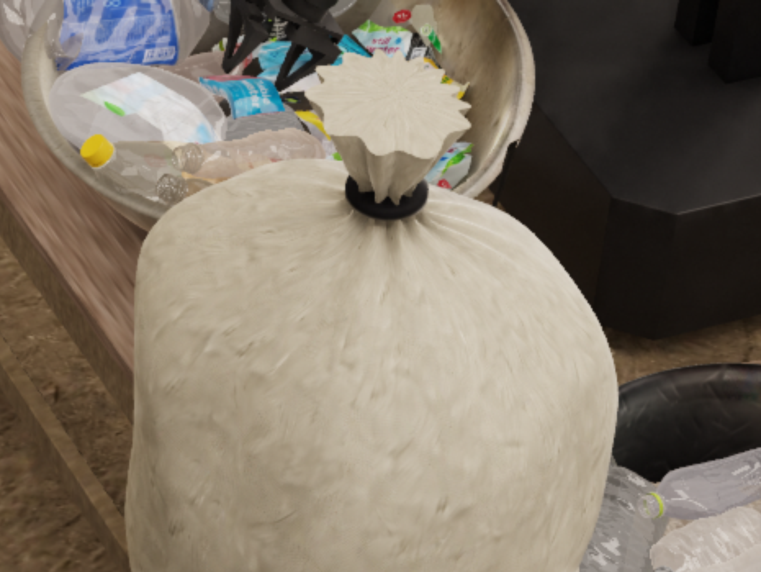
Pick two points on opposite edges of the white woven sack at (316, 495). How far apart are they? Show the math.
True span ~ 43.9 cm
Edge pixels: (126, 487), (600, 509)
Apparent span = sqrt((600 - 126)**2 + (509 - 487)**2) = 475 px
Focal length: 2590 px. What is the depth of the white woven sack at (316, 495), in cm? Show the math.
Distance = focal length * true span / apparent span = 2590 * 43.9 / 475 = 239.4 cm
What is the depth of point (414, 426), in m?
2.237
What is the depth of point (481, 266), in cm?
231.8
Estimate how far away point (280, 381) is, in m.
2.270
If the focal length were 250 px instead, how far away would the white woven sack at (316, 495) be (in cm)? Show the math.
Distance = focal length * true span / apparent span = 250 * 43.9 / 475 = 23.1 cm
